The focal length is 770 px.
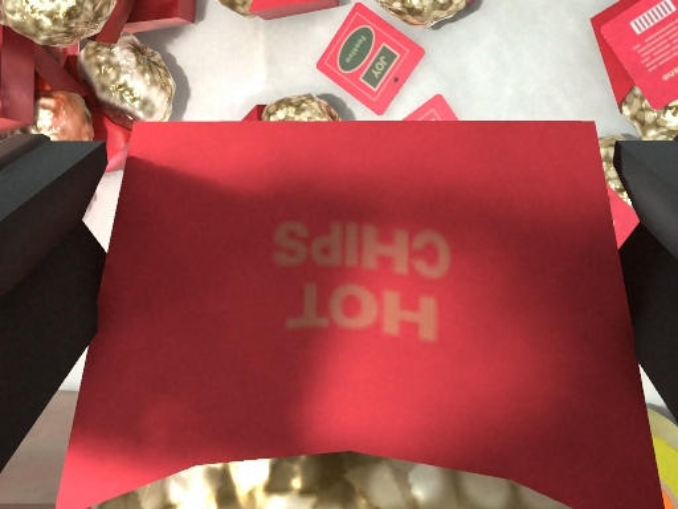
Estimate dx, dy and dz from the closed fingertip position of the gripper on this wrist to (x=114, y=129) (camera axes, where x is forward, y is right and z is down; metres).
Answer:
(0.412, -0.154, -0.077)

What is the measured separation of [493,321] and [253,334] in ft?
0.094

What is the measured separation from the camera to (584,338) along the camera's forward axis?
0.297ft

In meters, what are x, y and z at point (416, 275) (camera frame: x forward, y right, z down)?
(0.092, 0.009, 0.002)

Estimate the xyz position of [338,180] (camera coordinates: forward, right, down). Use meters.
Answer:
(0.093, 0.000, -0.009)

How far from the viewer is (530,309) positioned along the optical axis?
9.1 cm

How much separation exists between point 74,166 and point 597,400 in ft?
0.218

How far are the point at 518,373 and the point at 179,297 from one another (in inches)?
1.64

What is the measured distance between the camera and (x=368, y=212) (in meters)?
0.092

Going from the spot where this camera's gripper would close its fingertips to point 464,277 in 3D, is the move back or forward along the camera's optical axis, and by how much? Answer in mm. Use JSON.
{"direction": "back", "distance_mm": 18}

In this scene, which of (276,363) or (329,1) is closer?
(276,363)

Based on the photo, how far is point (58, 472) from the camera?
406 mm

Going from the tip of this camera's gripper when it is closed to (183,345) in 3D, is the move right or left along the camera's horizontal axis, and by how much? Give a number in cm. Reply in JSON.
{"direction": "left", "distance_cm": 2.2}

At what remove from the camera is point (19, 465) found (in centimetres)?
42.9

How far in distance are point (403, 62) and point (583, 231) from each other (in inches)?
16.25

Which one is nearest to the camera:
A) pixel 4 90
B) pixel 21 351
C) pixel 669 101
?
pixel 21 351

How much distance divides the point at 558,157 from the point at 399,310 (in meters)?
0.026

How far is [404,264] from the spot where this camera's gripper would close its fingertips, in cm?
2.0

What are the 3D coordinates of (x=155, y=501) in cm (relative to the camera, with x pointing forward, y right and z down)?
(9.7, -2.3, 3.1)

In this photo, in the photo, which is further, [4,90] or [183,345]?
[4,90]

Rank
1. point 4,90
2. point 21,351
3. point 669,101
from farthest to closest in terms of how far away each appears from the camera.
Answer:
point 4,90 > point 669,101 > point 21,351

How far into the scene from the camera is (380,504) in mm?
93

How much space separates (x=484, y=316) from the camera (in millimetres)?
91

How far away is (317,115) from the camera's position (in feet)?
1.550

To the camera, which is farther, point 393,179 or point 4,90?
point 4,90

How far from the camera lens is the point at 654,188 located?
8.4 cm

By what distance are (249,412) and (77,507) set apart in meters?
0.025
